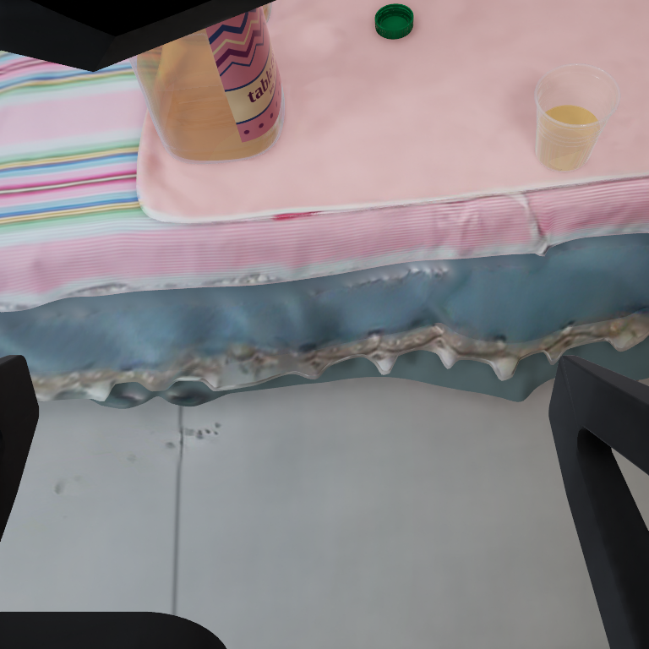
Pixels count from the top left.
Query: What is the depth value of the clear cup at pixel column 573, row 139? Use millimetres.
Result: From where the picture was taken, the clear cup at pixel column 573, row 139 is about 563 mm away.
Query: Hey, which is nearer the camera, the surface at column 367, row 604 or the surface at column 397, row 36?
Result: From the camera's viewpoint, the closer of the surface at column 367, row 604 and the surface at column 397, row 36 is the surface at column 397, row 36.
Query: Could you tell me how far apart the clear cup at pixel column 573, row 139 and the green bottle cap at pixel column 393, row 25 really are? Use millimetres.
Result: The clear cup at pixel column 573, row 139 and the green bottle cap at pixel column 393, row 25 are 254 mm apart.
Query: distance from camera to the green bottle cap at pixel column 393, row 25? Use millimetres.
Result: The depth of the green bottle cap at pixel column 393, row 25 is 711 mm.
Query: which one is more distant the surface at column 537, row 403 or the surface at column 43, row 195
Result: Ranking the surface at column 537, row 403 and the surface at column 43, row 195 by depth, the farther comes out as the surface at column 537, row 403.
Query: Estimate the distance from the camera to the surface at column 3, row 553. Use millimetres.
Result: Relative to the camera, the surface at column 3, row 553 sits at a depth of 973 mm.
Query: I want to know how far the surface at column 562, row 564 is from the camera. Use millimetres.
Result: The surface at column 562, row 564 sits 876 mm from the camera.
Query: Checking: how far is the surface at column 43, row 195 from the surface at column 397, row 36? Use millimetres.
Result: The distance of the surface at column 43, row 195 from the surface at column 397, row 36 is about 387 mm.
